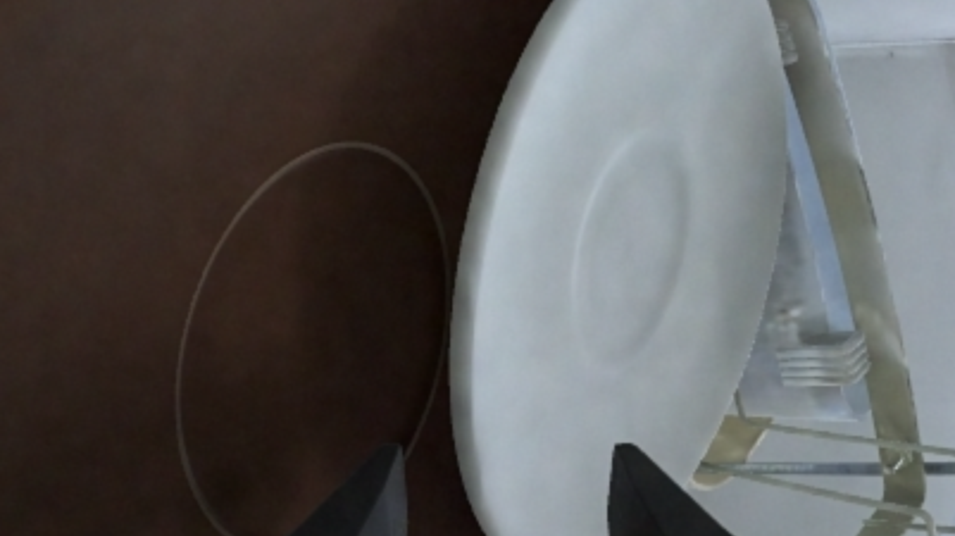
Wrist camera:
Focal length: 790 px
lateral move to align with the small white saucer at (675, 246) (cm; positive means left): -4.0
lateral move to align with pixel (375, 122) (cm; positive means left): 1.9
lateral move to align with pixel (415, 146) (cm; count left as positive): 1.5
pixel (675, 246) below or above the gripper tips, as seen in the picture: above
